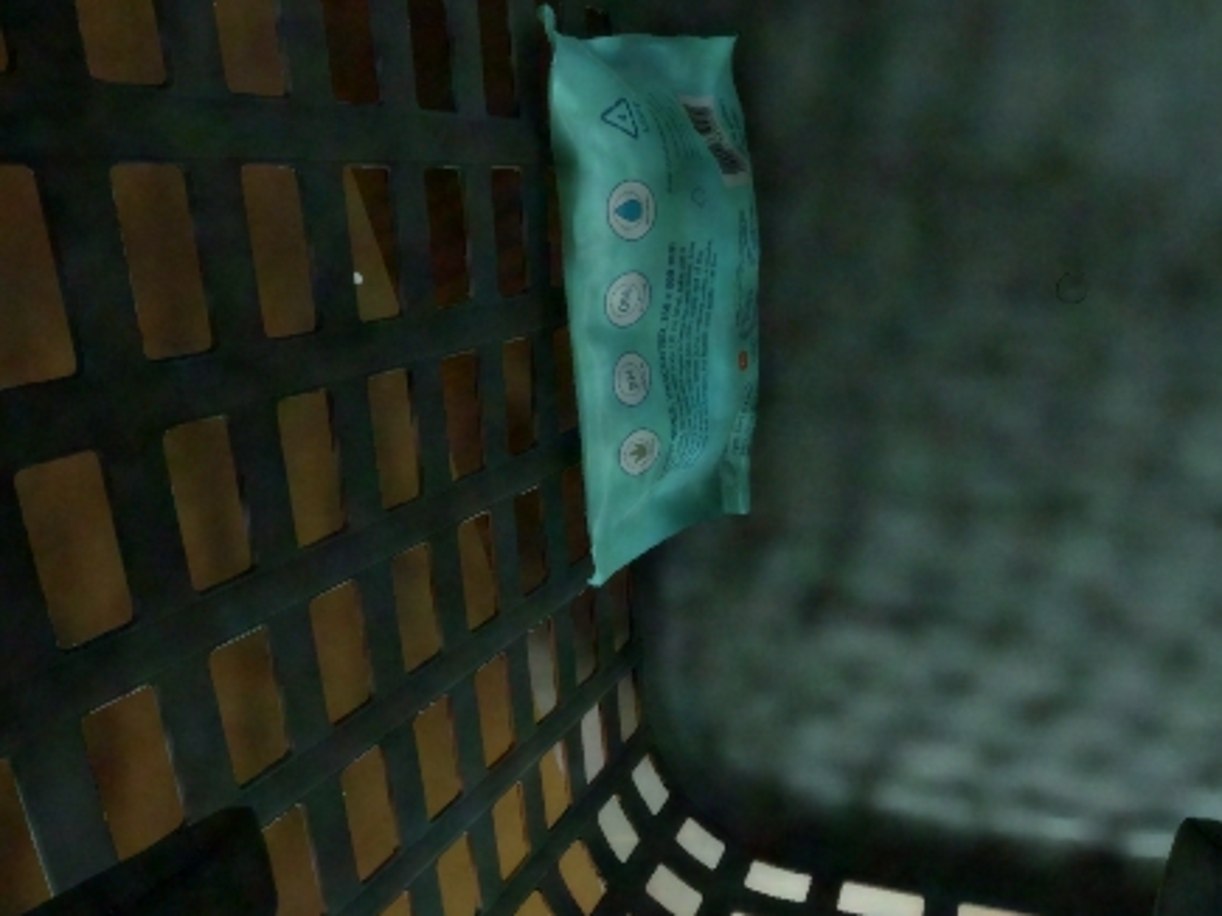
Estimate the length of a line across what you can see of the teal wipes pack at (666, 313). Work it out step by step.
Real size ≈ 12.3 cm
Opposite edges: (640, 34), (686, 528)
Apparent size = √((686 − 640)² + (528 − 34)²) = 496 px
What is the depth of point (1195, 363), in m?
0.246
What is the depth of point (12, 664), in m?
0.129
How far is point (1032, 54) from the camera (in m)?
0.235
